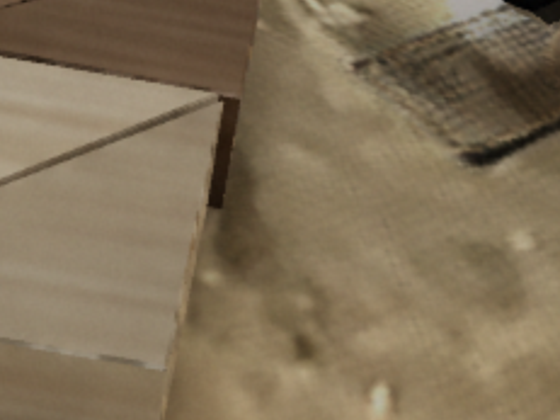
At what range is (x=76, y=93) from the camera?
0.478 feet

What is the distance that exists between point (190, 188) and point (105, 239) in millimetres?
15

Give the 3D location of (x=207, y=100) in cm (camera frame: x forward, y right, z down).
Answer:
(15.0, -1.1, -1.6)

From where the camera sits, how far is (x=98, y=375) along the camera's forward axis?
11.6cm

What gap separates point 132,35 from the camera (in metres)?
0.158

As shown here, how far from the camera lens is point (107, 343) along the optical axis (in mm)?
116

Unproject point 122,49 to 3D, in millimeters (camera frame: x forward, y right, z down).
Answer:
(155, -24, -25)

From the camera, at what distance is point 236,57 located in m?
0.158

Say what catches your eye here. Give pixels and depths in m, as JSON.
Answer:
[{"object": "brown triangle", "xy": [212, 25], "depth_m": 0.163}, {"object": "pale triangle", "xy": [61, 362], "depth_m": 0.115}]

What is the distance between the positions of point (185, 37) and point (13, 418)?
0.066 metres

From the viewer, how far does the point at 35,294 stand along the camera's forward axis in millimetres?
119

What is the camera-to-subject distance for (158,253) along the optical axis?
0.126 meters

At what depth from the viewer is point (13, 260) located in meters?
0.122
